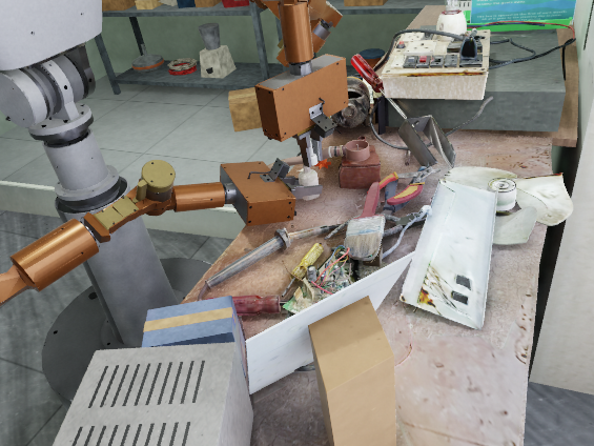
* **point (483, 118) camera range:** 1029 mm.
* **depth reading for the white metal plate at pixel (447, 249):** 739 mm.
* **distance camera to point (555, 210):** 808 mm.
